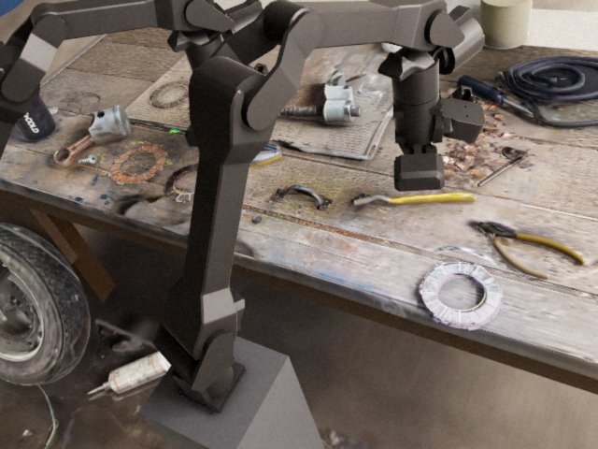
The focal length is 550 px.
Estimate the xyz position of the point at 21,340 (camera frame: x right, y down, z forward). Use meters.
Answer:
(-0.688, 0.289, 1.377)

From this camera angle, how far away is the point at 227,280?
1.938 ft

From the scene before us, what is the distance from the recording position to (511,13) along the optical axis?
1.012m

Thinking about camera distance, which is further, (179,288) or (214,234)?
(179,288)

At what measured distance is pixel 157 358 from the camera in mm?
1336

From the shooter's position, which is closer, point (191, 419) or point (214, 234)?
point (214, 234)

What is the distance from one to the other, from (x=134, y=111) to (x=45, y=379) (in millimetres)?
700

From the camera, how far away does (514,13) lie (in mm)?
1012

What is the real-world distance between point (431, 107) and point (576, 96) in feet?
1.222

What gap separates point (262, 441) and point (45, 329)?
2.708 ft

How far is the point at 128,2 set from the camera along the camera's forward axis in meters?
0.722

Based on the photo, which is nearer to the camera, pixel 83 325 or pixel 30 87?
pixel 30 87

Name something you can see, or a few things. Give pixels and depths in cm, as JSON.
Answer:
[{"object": "silver piston", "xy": [106, 130], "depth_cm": 107.2}, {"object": "white cylindrical container", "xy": [140, 374], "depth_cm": 133.3}, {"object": "pliers", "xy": [502, 252], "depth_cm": 73.5}, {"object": "black coil", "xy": [559, 70], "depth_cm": 97.3}, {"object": "soldering iron", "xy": [490, 94], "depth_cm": 94.9}]

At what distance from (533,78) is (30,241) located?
3.630 ft

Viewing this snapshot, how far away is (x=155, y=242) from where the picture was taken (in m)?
1.036

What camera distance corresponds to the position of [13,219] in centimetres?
132.4

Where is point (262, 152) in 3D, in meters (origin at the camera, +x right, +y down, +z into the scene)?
(-0.064, -0.124, 0.965)

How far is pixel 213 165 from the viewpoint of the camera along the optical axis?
0.520 metres
